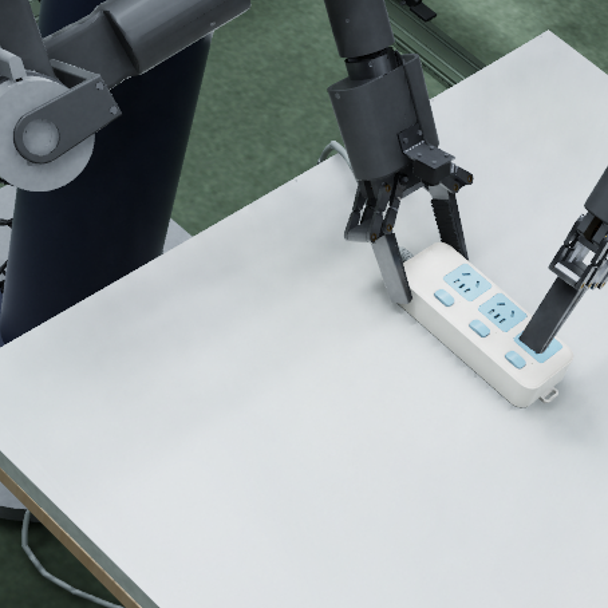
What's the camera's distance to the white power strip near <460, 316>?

1.37 metres

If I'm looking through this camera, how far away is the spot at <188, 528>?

1.21 metres

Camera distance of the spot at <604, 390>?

1.39 metres

